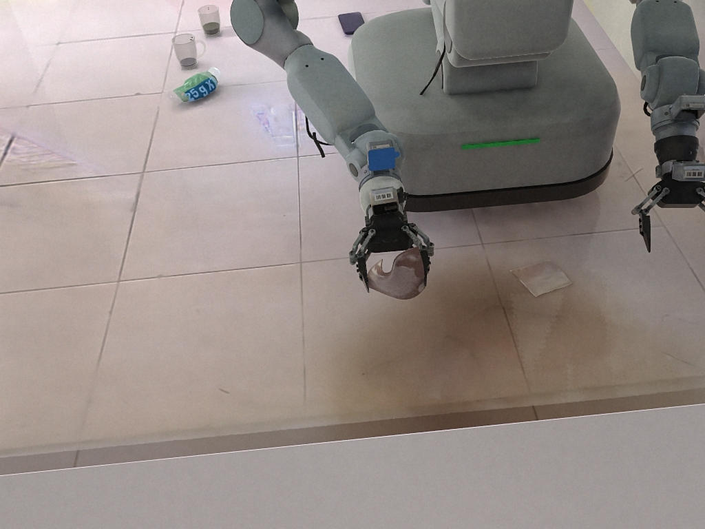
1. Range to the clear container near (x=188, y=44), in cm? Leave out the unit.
215
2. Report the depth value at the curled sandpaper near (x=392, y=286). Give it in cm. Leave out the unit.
103
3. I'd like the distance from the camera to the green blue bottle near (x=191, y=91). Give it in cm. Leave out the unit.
205
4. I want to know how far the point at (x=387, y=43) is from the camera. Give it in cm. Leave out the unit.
166
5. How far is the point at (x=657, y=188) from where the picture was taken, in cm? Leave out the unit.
114
